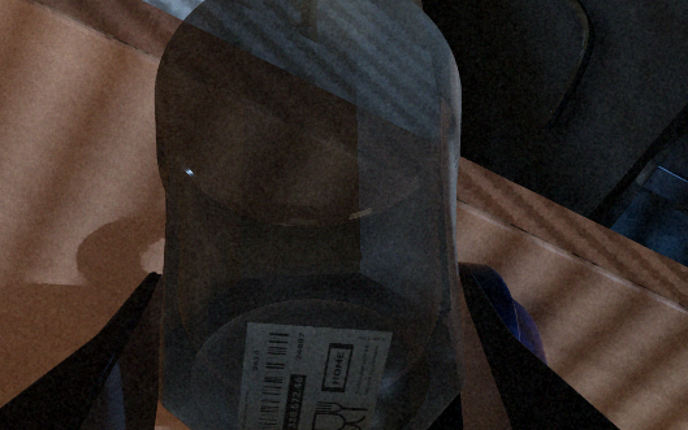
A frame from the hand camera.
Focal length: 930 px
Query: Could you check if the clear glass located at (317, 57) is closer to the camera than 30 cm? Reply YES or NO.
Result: YES.
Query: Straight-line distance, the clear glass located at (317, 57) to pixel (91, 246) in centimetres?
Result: 14.9
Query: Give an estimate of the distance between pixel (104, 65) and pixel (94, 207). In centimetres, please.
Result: 5.6
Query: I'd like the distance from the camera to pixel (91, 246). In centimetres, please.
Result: 32.7
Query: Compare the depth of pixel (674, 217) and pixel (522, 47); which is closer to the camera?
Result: pixel (674, 217)
